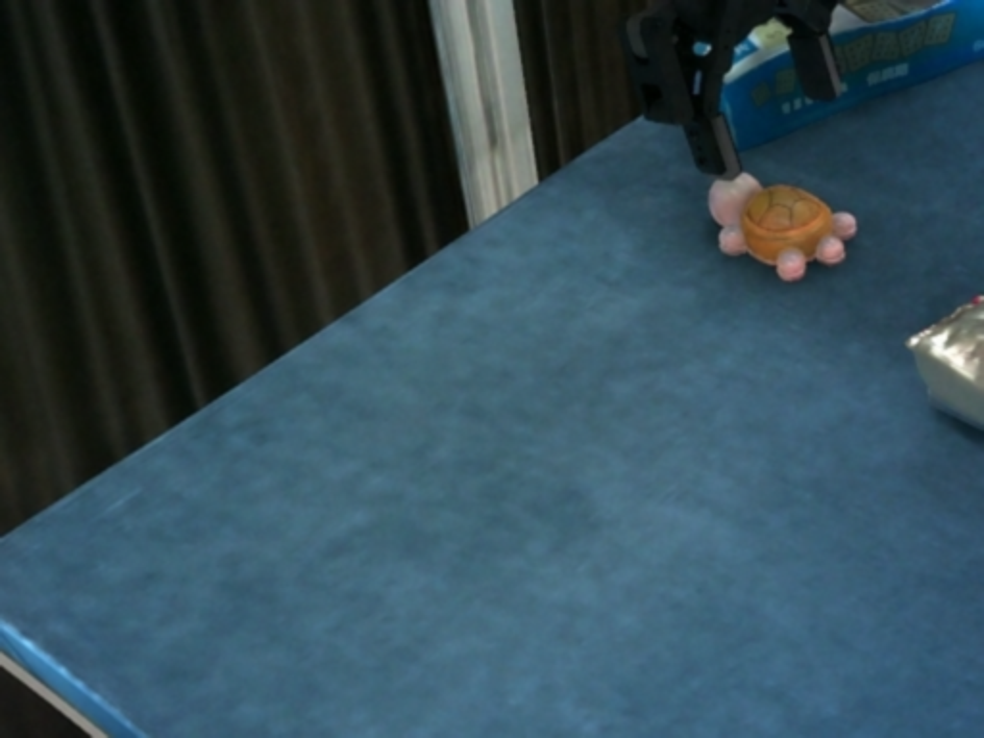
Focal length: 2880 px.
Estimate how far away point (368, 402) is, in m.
1.49
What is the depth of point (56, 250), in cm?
151.1
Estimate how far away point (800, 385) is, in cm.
145.7
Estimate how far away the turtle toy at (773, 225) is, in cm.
160.7
